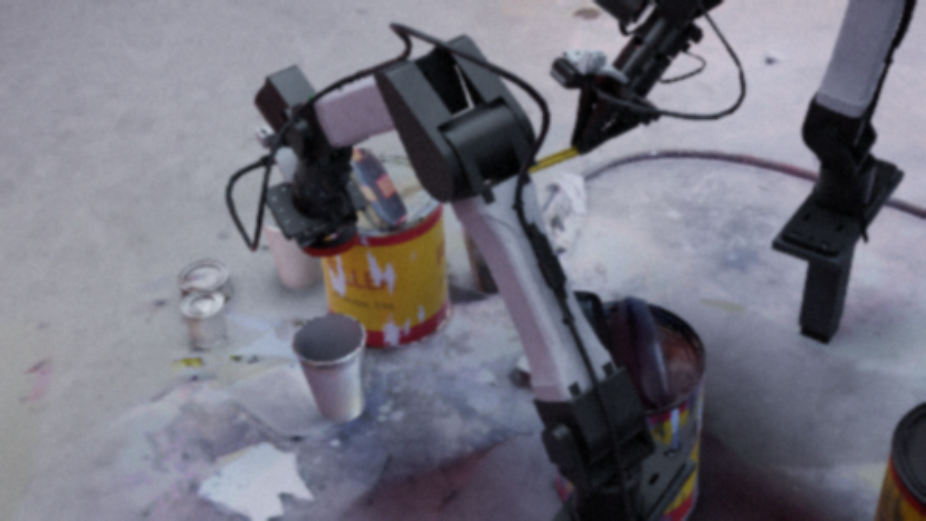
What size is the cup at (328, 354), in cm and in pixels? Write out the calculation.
Physical size: about 13.4 cm
Endpoints: (327, 419), (329, 313)
Size in the image = sqrt((329 - 327)^2 + (419 - 313)^2) = 106 px
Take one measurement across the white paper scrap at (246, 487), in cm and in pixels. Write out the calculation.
Physical size: about 10.6 cm
Endpoints: (209, 501), (295, 470)
Size in the image = sqrt((295 - 209)^2 + (501 - 470)^2) = 91 px
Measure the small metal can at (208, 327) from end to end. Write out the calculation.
Physical size: about 7.7 cm
Endpoints: (199, 291), (213, 347)
Size in the image = sqrt((213 - 199)^2 + (347 - 291)^2) = 58 px
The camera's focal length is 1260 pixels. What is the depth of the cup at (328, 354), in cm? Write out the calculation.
Depth = focal length * physical size / size in the image = 1260 * 13.4 / 106 = 159.3 cm
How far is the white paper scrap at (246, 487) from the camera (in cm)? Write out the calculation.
Depth = focal length * physical size / size in the image = 1260 * 10.6 / 91 = 146.8 cm
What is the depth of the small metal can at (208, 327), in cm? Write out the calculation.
Depth = focal length * physical size / size in the image = 1260 * 7.7 / 58 = 167.3 cm
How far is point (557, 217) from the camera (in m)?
1.81
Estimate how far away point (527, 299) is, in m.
1.08
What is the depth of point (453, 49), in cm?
95.5
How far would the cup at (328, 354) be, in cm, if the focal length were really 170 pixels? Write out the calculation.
Depth = focal length * physical size / size in the image = 170 * 13.4 / 106 = 21.5 cm
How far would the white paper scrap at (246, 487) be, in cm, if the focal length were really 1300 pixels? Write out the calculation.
Depth = focal length * physical size / size in the image = 1300 * 10.6 / 91 = 151.4 cm
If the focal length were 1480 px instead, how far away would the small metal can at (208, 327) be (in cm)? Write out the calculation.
Depth = focal length * physical size / size in the image = 1480 * 7.7 / 58 = 196.5 cm
